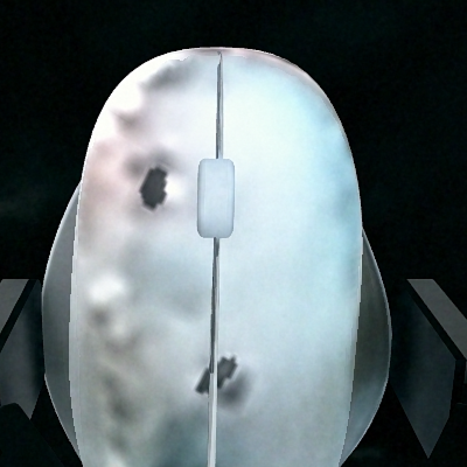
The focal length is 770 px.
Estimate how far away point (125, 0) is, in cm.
15.2
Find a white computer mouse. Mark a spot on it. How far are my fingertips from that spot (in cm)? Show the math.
Where the fingertips would meet: at (216, 323), depth ≈ 15.5 cm
White computer mouse: at (202, 244), depth ≈ 12.6 cm
Forward = object depth - fingertip depth = 12.6 - 15.5 = -2.9 cm
Right of the fingertips ≈ -0.3 cm
Down from the fingertips ≈ -1.6 cm
Distance = √(forward² + right² + down²) = √((-2.9)² + (-0.3)² + (-1.6)²) = 3.3 cm
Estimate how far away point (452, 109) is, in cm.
15.8
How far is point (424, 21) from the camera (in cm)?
15.3
